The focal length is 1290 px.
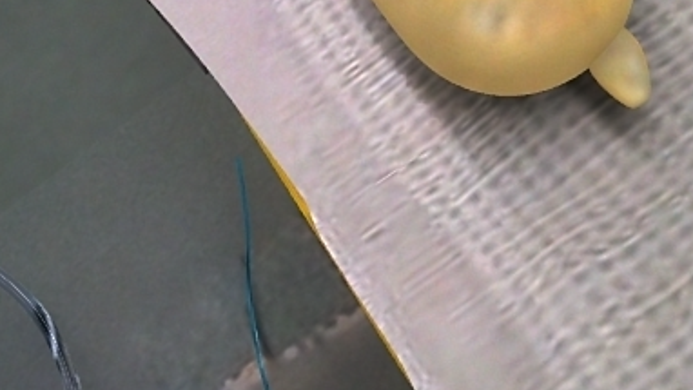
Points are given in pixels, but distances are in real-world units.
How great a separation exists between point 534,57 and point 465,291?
0.360ft

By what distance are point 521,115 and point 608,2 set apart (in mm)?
84

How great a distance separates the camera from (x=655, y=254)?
1.790 feet

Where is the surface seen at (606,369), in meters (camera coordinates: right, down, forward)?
(0.105, 0.070, 0.533)

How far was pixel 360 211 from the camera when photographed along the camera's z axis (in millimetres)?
590

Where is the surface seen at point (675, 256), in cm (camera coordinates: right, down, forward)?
(13.5, 2.5, 54.3)

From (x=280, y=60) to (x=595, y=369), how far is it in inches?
8.46

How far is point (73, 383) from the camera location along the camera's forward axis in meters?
1.123

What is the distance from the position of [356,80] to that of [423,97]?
1.38 inches

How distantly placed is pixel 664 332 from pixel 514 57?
128mm

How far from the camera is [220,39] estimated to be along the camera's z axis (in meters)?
0.648

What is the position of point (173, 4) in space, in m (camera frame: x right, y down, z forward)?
(-0.090, -0.099, 0.665)

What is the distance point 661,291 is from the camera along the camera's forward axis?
539 millimetres

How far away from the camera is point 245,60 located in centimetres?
63.9

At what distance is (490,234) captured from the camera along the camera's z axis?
569 millimetres

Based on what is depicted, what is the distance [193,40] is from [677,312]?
0.896ft

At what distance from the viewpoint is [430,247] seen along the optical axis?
0.574m

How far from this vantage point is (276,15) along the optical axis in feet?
2.114
